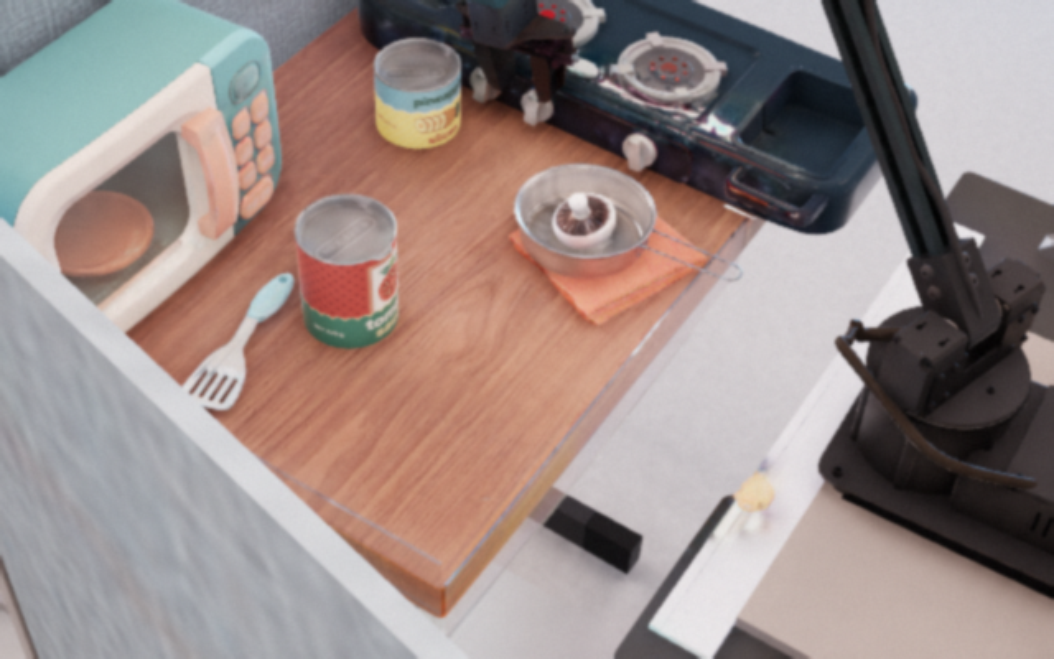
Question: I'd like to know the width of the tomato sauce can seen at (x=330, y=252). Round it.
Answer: It measures about 0.06 m.

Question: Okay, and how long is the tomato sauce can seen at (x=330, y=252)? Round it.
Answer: It measures roughly 0.10 m.

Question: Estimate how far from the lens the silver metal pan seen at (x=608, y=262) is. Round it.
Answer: It's about 1.04 m away.

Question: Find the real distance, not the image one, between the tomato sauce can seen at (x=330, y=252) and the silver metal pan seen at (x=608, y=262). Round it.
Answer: It's about 0.20 m.

